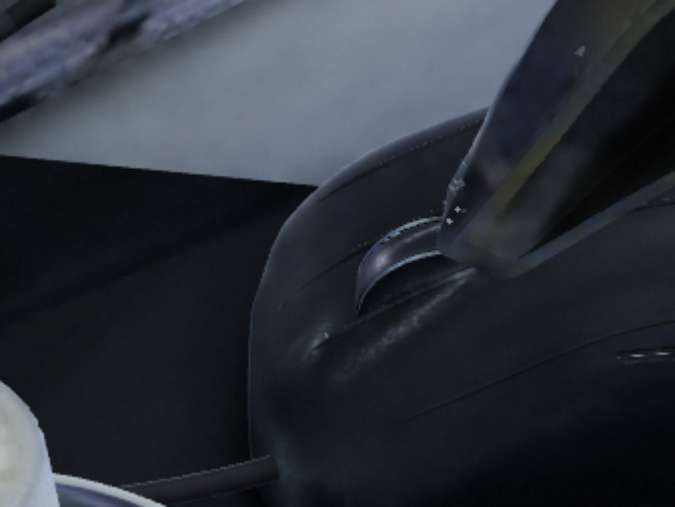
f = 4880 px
Query: What distance is there between the surface at (621, 347) and the surface at (387, 287) in inches?
Result: distance from the surface at (621, 347) to the surface at (387, 287) is roughly 1.3 inches
Query: What distance is there between the surface at (19, 351) and the surface at (121, 75) in inches?
Result: distance from the surface at (19, 351) to the surface at (121, 75) is roughly 2.3 inches
Query: What distance is there between the surface at (15, 239) and the surface at (197, 69) in inches?
Result: distance from the surface at (15, 239) to the surface at (197, 69) is roughly 1.7 inches
Query: depth from camera for the surface at (197, 69)
In inches, please.
Result: The camera sees the surface at (197, 69) at a depth of 28.1 inches.
Query: whats closer to the camera the surface at (121, 75) or the surface at (621, 347)
Result: Between the surface at (121, 75) and the surface at (621, 347), the one closer to the camera is the surface at (621, 347).
Query: Guess how far the surface at (15, 239) is from the lens. In inches, please.
Result: The z-distance from the camera to the surface at (15, 239) is 27.2 inches.
Query: Camera distance of the surface at (213, 115) in inches?
Result: The z-distance from the camera to the surface at (213, 115) is 27.8 inches.
